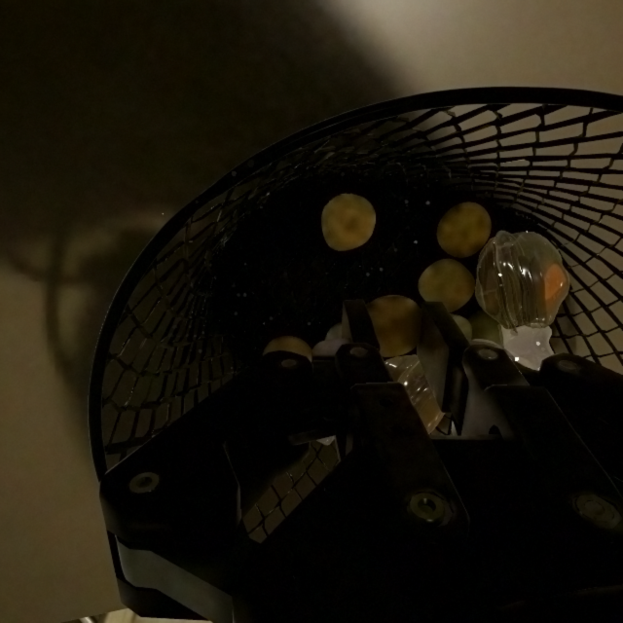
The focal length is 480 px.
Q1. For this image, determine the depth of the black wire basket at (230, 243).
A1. Approximately 21.5 centimeters.

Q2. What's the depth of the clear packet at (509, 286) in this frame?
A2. Approximately 20.3 centimeters.

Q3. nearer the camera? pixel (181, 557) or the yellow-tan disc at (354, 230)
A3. Pixel (181, 557).

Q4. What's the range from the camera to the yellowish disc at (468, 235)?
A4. Approximately 21.1 centimeters.

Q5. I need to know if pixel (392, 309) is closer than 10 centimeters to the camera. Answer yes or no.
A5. No.

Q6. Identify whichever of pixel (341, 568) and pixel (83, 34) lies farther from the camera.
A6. Pixel (83, 34).

